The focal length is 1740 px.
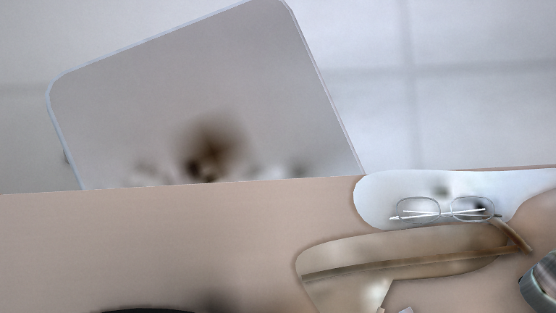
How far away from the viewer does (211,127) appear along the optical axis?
94.33 inches

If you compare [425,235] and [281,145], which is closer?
[425,235]

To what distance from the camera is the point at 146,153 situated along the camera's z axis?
2.38 metres

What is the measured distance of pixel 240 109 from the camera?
2.40 m

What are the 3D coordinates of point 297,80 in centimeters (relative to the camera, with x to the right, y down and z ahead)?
(2.8, -10.6, 242.2)

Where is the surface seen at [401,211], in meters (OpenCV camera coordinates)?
(0.148, 0.065, 2.081)

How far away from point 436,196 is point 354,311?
0.17m

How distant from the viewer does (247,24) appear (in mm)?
2430

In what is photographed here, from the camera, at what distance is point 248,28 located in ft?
7.97

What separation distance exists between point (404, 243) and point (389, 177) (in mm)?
81

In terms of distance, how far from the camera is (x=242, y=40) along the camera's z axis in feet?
7.95

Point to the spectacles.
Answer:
[439, 214]

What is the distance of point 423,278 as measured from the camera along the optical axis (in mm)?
2069

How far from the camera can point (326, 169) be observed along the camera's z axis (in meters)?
2.40

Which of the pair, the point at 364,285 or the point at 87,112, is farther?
the point at 87,112

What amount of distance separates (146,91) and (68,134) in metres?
0.12

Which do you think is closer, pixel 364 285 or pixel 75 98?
pixel 364 285

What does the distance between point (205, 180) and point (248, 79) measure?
0.15 metres
